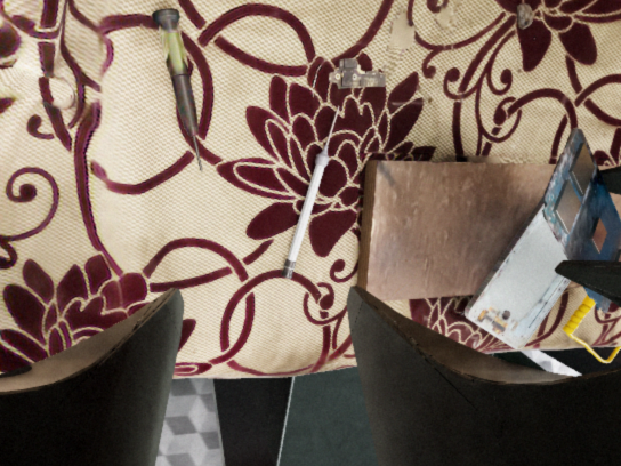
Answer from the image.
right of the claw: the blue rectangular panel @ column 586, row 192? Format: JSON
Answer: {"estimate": true}
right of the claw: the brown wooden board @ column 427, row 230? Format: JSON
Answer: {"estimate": true}
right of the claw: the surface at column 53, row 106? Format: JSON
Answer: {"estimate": false}
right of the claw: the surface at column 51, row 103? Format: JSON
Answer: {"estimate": false}
